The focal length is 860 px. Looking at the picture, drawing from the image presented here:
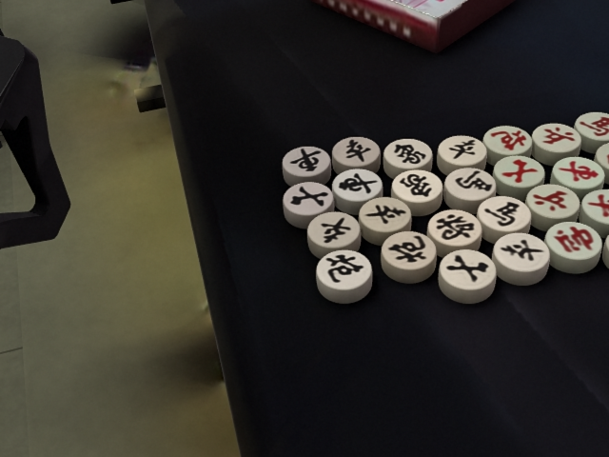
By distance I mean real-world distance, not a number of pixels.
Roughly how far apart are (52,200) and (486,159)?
26.3 centimetres

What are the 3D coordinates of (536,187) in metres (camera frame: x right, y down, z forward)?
(0.119, -0.021, 0.440)

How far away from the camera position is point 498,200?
0.434m

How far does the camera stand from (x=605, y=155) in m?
0.455

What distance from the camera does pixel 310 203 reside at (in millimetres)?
440

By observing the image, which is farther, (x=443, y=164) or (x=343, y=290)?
(x=443, y=164)

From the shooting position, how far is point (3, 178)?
1.682 metres

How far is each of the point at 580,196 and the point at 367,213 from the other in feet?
0.364

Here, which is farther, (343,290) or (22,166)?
(343,290)

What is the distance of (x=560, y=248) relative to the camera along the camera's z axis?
407 millimetres

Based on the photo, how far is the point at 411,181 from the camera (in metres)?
0.449

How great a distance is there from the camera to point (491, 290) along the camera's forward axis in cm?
39.8

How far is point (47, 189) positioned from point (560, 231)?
24.8 cm

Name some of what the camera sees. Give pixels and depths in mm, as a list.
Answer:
- black cannon (413, 255): 409 mm
- red general (578, 243): 409 mm
- black soldier (514, 252): 406 mm
- black elephant (411, 184): 447 mm

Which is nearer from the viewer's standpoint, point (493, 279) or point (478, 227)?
point (493, 279)

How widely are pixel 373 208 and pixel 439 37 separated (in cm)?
16.7

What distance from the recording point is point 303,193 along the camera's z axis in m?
0.446

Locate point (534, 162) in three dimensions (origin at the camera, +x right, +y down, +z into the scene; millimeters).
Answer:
(122, -35, 454)
